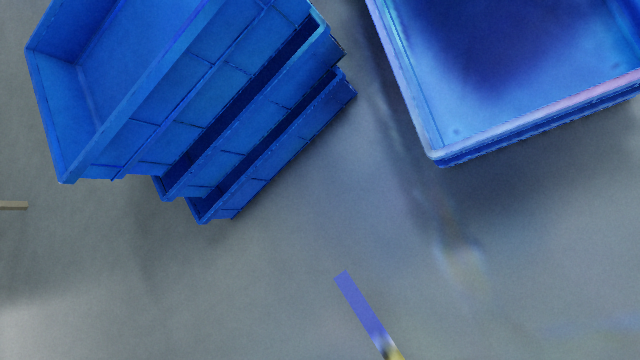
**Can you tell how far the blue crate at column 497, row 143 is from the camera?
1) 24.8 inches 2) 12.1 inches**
1) 24.8 inches

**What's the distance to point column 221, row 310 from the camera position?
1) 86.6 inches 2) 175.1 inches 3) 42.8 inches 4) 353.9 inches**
3) 42.8 inches

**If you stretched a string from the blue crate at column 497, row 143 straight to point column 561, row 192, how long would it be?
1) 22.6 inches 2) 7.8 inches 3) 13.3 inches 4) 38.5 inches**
2) 7.8 inches

